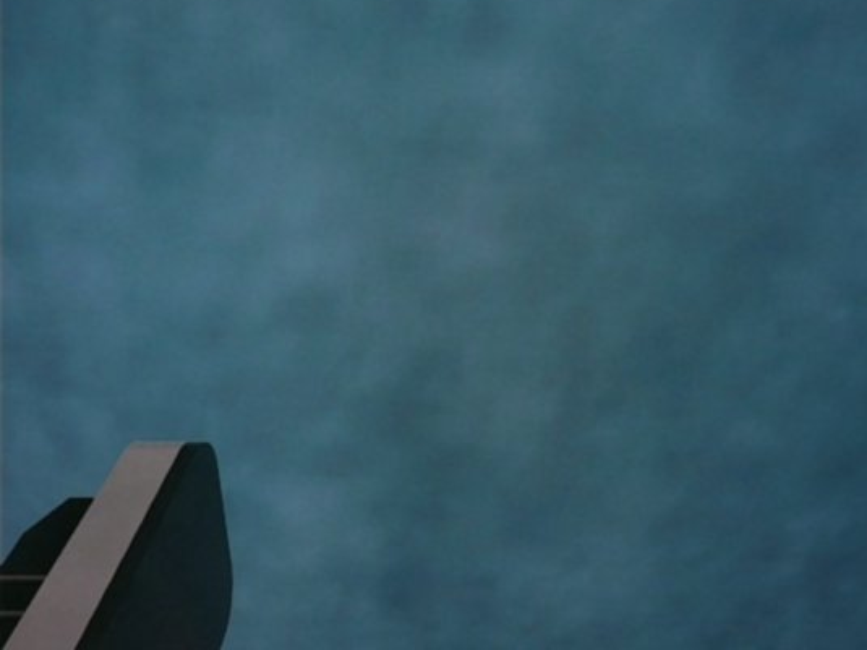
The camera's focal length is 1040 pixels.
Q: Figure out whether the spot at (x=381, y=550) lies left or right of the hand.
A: I'm going with left.
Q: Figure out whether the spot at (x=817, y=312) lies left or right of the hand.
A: I'm going with right.
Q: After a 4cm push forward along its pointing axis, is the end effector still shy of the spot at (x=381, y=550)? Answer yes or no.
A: Yes.
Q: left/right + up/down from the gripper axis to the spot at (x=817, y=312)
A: Go 0.047m to the right and 0.019m down.
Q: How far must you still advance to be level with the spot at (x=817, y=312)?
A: Approx. 0.082m.
